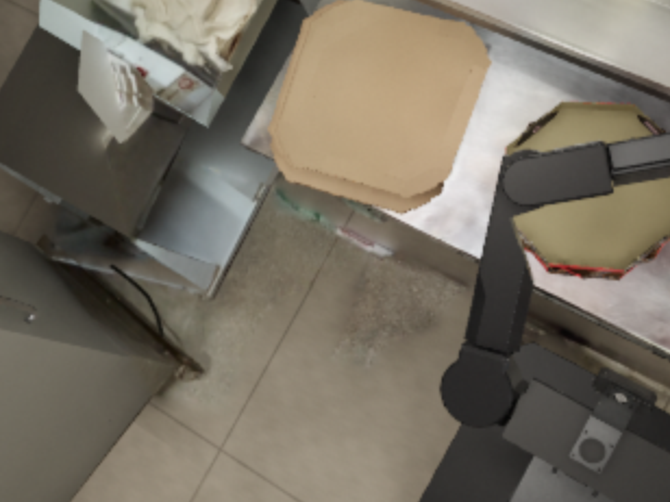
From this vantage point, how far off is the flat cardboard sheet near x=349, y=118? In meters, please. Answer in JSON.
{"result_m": 2.42}
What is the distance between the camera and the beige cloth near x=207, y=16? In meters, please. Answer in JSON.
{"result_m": 2.81}
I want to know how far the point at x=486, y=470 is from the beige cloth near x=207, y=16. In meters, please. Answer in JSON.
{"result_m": 1.46}
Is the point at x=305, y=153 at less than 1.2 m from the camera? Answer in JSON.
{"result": false}
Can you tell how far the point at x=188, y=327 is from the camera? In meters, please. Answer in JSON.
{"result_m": 3.39}
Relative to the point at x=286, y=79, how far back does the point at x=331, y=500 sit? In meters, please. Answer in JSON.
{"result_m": 0.71}
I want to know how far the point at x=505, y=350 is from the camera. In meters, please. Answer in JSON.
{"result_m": 1.78}
